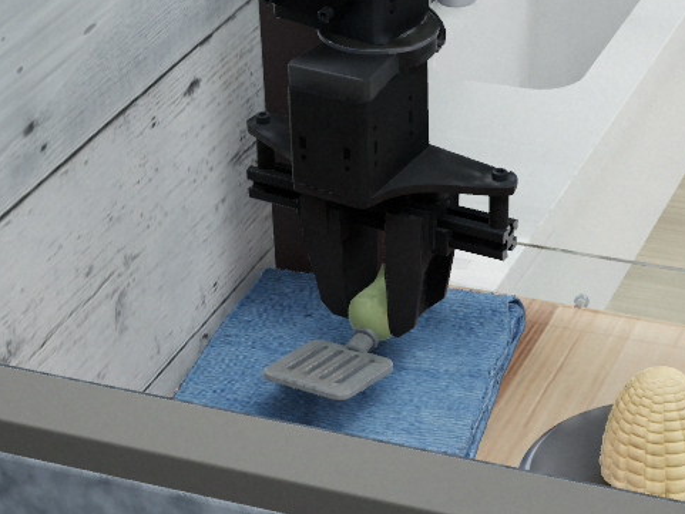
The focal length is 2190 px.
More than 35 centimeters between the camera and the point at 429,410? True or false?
true

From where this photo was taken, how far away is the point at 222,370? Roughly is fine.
around 78 centimeters

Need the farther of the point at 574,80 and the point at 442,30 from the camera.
the point at 574,80

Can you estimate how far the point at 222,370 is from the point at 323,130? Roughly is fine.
around 12 centimeters

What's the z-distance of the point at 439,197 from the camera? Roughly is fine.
around 73 centimeters

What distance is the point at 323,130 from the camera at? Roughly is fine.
around 70 centimeters

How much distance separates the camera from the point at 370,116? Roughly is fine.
around 69 centimeters

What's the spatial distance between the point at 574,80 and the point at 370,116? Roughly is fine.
around 49 centimeters

